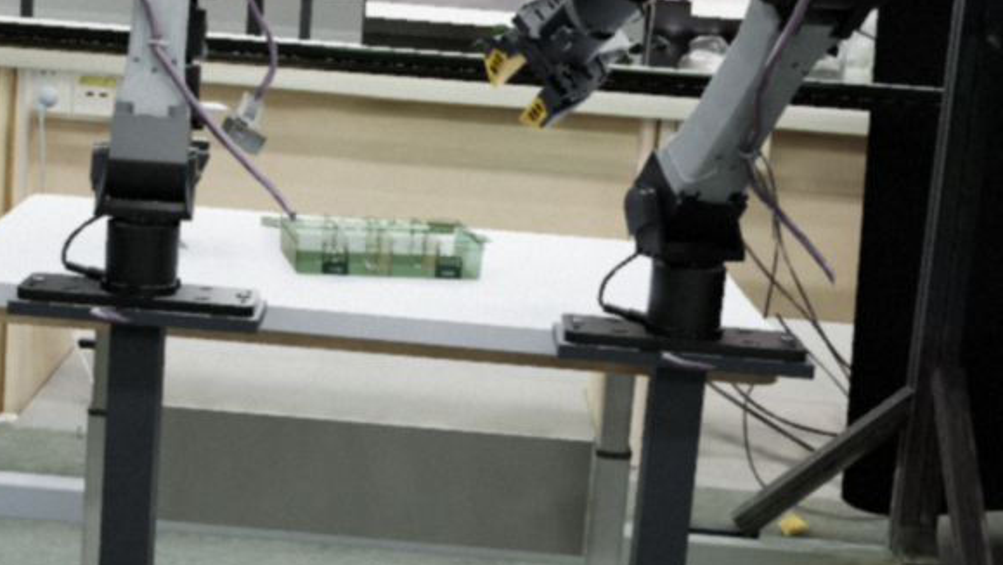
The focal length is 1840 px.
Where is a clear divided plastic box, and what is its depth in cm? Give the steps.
Location: (317, 246)
Edge pixels: (280, 242), (486, 251)
Apparent size = √((486 - 280)² + (251 - 242)²) = 206 px
Actual size ≈ 21.1 cm
Distance from the camera = focal length · actual size / apparent size = 1840 · 21.1 / 206 = 188.5 cm
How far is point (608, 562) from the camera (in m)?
2.09
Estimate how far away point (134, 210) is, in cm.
153.7
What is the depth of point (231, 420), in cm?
215.1
